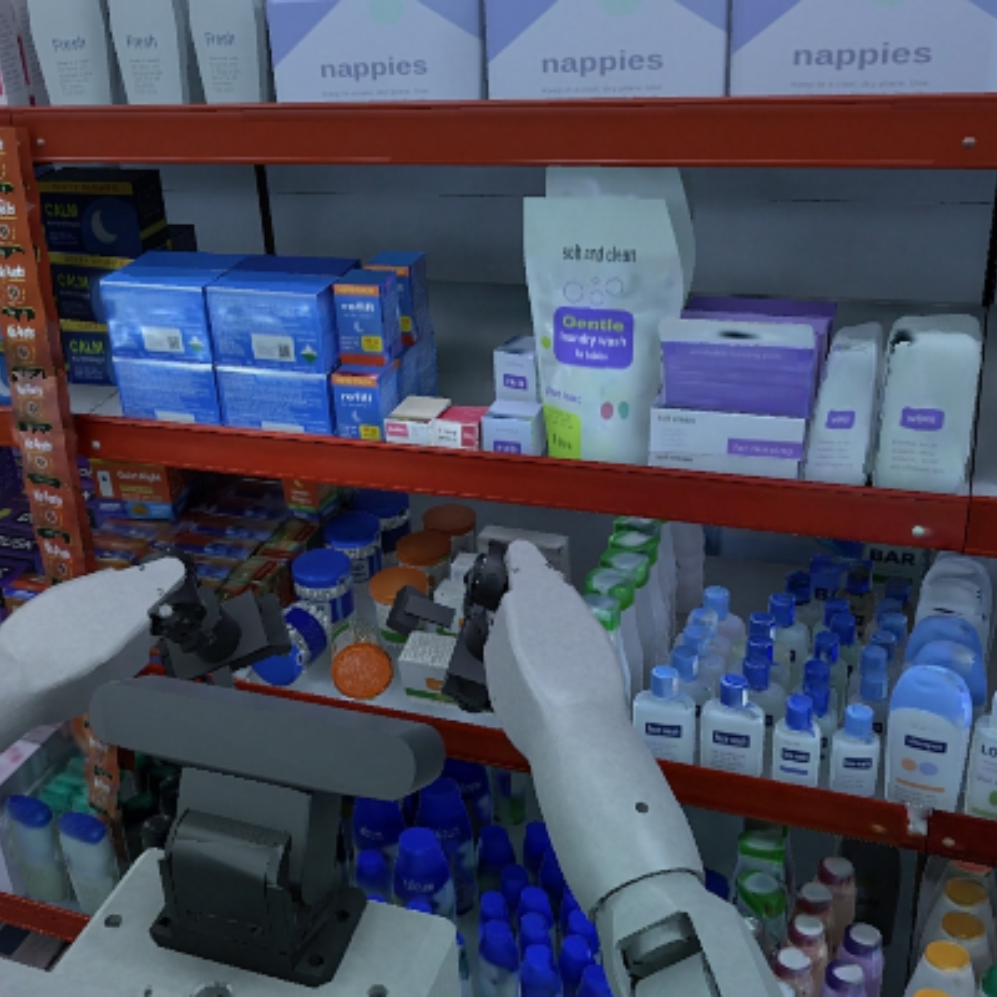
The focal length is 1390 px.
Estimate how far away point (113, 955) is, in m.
0.694
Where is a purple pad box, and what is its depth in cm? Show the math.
Pixel: (696, 372)
Opposite edges: (660, 362), (814, 372)
Size in the image = √((814 - 660)² + (372 - 362)²) = 154 px
Real size ≈ 12.3 cm
Depth = focal length · real size / size in the image = 1390 · 12.3 / 154 = 111.0 cm
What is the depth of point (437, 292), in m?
1.733
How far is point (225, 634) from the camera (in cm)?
136.5
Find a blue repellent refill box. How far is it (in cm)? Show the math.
Pixel: (365, 412)
Opposite edges: (362, 366), (370, 440)
Size in the image = √((370 - 362)² + (440 - 366)²) = 74 px
Real size ≈ 7.2 cm
Depth = focal length · real size / size in the image = 1390 · 7.2 / 74 = 135.2 cm
